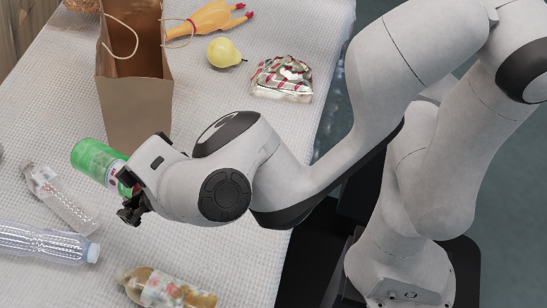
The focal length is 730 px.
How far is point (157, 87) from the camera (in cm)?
136.3
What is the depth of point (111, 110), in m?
1.39
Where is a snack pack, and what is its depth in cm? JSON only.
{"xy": [269, 77], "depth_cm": 174.2}
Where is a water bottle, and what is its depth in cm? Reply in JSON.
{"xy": [56, 251], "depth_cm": 132.8}
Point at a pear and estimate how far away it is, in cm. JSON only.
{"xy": [222, 53], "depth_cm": 174.2}
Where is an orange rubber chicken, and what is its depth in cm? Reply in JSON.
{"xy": [211, 21], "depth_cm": 183.9}
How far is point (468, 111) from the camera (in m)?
1.07
